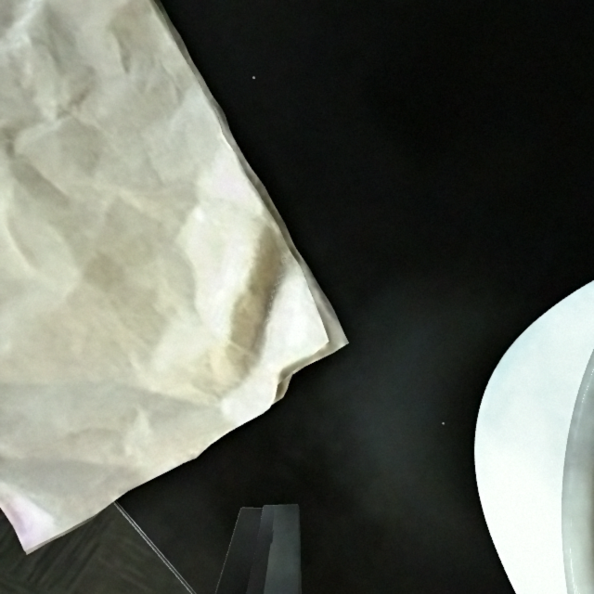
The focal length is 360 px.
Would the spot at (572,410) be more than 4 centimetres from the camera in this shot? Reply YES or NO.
YES.
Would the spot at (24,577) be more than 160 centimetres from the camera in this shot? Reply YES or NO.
NO.
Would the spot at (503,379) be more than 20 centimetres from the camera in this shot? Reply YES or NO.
NO.
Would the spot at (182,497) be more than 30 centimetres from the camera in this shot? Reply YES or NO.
NO.
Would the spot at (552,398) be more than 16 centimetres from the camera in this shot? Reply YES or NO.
NO.
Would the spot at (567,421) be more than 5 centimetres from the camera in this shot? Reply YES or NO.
YES.
